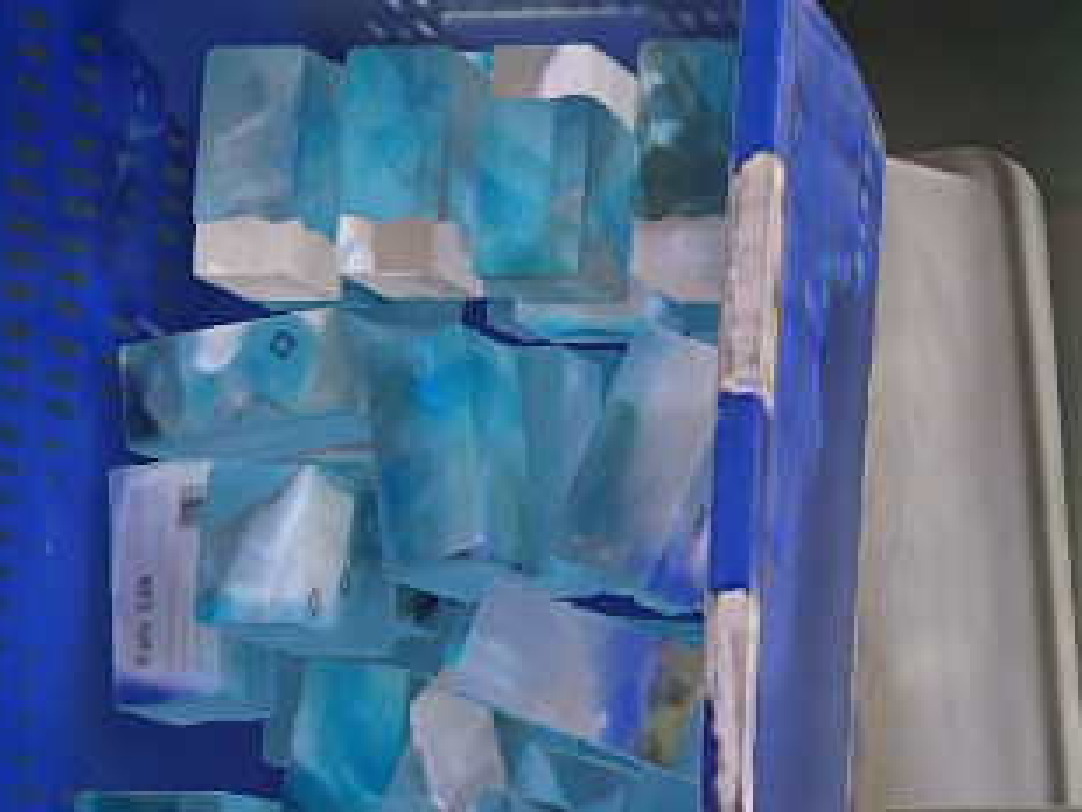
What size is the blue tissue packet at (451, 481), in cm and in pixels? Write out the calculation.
True size ~ 15.7 cm
Opposite edges: (438, 329), (462, 594)
Apparent size = sqrt((462 - 438)**2 + (594 - 329)**2) = 266 px
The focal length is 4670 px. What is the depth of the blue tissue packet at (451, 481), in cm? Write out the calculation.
Depth = focal length * true size / apparent size = 4670 * 15.7 / 266 = 275.6 cm
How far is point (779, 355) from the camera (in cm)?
255.5
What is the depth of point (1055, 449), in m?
3.158
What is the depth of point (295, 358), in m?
2.678
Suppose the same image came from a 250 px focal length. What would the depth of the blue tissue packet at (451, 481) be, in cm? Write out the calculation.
Depth = focal length * true size / apparent size = 250 * 15.7 / 266 = 14.8 cm
